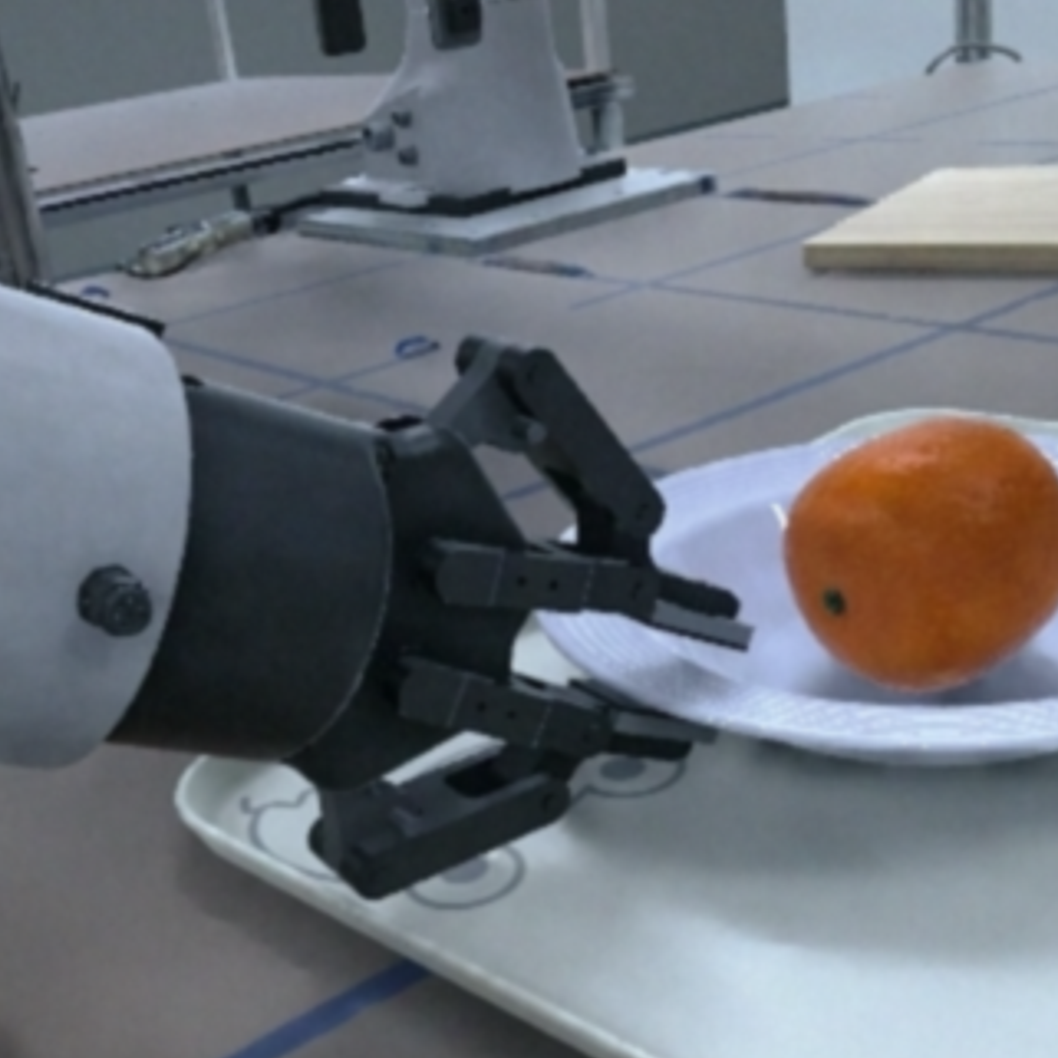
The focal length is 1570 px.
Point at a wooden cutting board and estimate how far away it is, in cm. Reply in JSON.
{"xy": [1029, 219], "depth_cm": 93.8}
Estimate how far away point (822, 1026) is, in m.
0.323
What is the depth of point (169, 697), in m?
0.291
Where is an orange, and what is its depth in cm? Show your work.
Pixel: (868, 542)
Edge pixels: (877, 438), (994, 671)
Apparent size = √((994 − 877)² + (671 − 438)²) = 261 px
Real size ≈ 7.0 cm
Depth = focal length × real size ÷ apparent size = 1570 × 7.0 ÷ 261 = 42.1 cm
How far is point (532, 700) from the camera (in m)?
0.358
